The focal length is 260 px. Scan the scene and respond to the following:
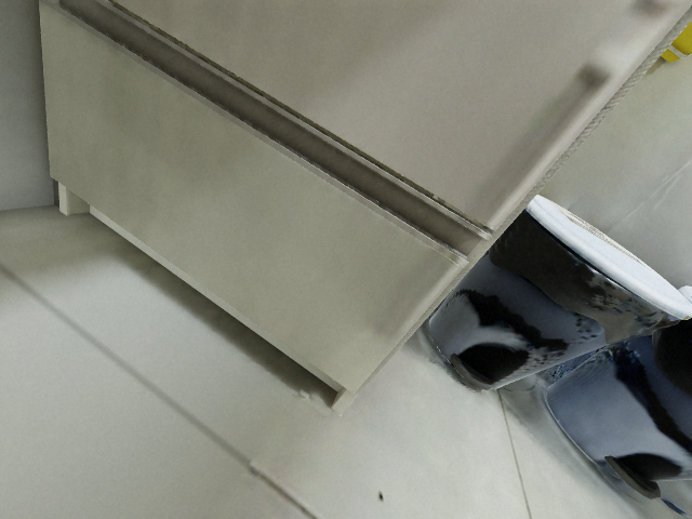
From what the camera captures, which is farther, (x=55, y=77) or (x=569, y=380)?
(x=569, y=380)

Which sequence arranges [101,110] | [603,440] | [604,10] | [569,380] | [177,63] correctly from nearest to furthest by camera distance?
[604,10] → [177,63] → [101,110] → [603,440] → [569,380]

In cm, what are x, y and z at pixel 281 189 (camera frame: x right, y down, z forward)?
(-6.4, -6.9, 25.9)

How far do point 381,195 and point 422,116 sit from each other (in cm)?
7.2

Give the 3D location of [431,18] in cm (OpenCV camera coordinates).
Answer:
(5.9, -16.5, 17.8)

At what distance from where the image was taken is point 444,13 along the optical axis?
17.5cm

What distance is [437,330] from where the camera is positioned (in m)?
0.617

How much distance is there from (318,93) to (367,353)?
0.850 ft

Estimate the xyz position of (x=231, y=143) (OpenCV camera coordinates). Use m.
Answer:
(-0.114, -0.116, 0.259)

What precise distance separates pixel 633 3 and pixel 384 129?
0.151m

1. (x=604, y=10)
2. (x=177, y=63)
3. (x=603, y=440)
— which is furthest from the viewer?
(x=603, y=440)

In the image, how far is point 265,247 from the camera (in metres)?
0.289

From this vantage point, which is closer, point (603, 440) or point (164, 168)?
point (164, 168)

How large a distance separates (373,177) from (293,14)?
14.0 centimetres

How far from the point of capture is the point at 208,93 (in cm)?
26.8

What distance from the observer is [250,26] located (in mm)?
218

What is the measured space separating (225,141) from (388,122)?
0.164 m

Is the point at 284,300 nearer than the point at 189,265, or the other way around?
the point at 284,300

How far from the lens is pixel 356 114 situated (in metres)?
0.214

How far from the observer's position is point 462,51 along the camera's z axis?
17.9 cm

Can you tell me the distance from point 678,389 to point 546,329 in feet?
0.835

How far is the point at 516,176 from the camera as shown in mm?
192

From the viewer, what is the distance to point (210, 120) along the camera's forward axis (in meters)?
0.259
